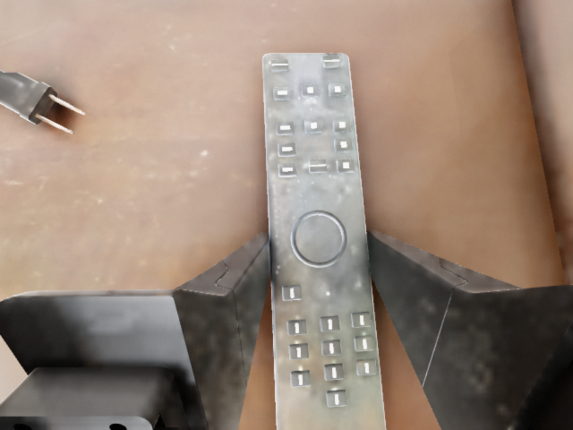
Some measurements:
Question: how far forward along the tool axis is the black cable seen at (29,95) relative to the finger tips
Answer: 34 mm

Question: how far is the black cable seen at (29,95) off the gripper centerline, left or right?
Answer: 140 mm to the left

